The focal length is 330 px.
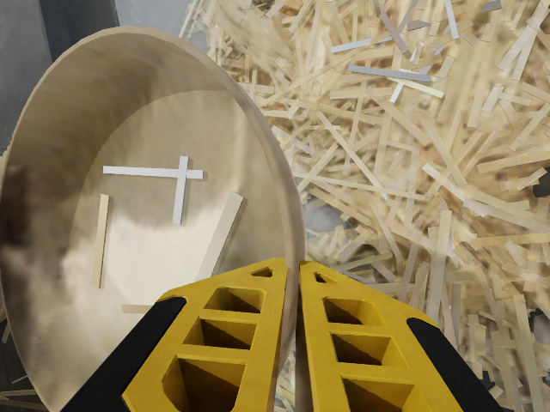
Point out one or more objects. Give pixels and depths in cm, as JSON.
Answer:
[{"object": "white bamboo offcuts", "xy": [182, 172], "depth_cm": 13.6}, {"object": "flat bamboo offcut", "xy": [225, 226], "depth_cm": 12.7}]

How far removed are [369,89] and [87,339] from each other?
25.2 cm

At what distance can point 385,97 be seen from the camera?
25.6 cm

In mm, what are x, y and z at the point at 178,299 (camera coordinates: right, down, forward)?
(-20, 19, 67)

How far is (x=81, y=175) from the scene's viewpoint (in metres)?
0.173

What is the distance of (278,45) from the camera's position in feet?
0.929

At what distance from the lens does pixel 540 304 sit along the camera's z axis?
0.765ft

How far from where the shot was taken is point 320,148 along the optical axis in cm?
28.5

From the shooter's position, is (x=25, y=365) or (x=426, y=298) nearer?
(x=25, y=365)

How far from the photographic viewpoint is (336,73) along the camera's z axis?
10.56 inches

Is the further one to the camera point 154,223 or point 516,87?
point 516,87

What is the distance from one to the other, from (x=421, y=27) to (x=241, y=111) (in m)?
0.194

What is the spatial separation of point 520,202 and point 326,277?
0.214 metres

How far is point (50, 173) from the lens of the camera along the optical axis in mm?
169

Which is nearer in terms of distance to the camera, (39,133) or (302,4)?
(39,133)

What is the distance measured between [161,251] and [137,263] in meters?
0.016

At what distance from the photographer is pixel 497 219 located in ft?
0.764

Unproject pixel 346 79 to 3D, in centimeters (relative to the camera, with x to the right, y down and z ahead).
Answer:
(5.8, -10.3, 26.3)
